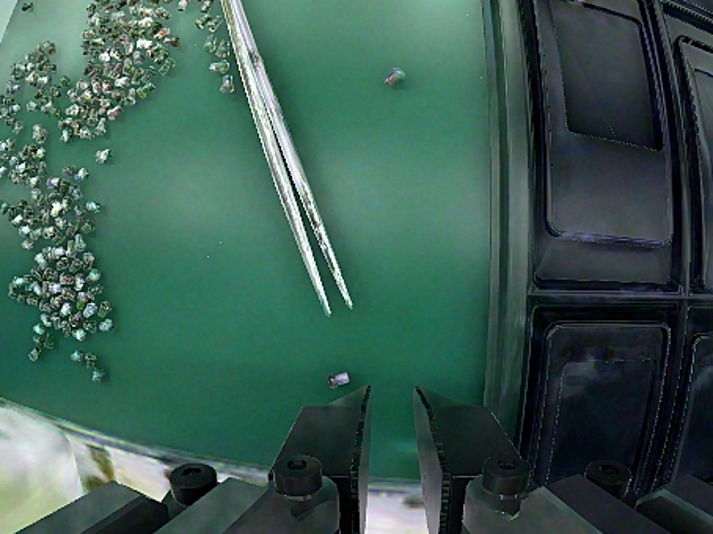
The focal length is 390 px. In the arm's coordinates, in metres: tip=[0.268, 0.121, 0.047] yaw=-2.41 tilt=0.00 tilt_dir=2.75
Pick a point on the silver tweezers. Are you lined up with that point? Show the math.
Silver tweezers: at (237, 21)
Where the gripper would land: (391, 374)
Offset right in the picture ≈ -0.055 m
Offset up in the picture ≈ 0.125 m
Picture right, in the arm's axes = (cos(yaw), sin(yaw)) = (cos(-2.41), sin(-2.41)) = (-0.744, -0.668)
Picture up, in the arm's axes = (-sin(yaw), cos(yaw)) = (0.668, -0.744)
Move = offset right × picture right + offset up × picture up = -0.055 × (-0.744, -0.668) + 0.125 × (0.668, -0.744) = (0.124, -0.056) m
Target = tip + move = (0.268, 0.121) + (0.124, -0.056) = (0.392, 0.065) m
Length of the move = √(0.124² + (-0.056)²) = 0.136 m
Lined up (within 0.02 m)? 0.136 ≥ 0.02, so no
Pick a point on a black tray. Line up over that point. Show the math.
Black tray: at (581, 291)
Where the gripper would land: (391, 374)
Offset right in the picture ≈ 0.063 m
Offset up in the picture ≈ 0.030 m
Picture right, in the arm's axes = (cos(yaw), sin(yaw)) = (cos(-2.41), sin(-2.41)) = (-0.744, -0.668)
Picture up, in the arm's axes = (-sin(yaw), cos(yaw)) = (0.668, -0.744)
Move = offset right × picture right + offset up × picture up = 0.063 × (-0.744, -0.668) + 0.030 × (0.668, -0.744) = (-0.027, -0.064) m
Target = tip + move = (0.268, 0.121) + (-0.027, -0.064) = (0.241, 0.057) m
Length of the move = √((-0.027)² + (-0.064)²) = 0.069 m
Lined up before moving (within 0.02 m)? 0.069 ≥ 0.02, so no
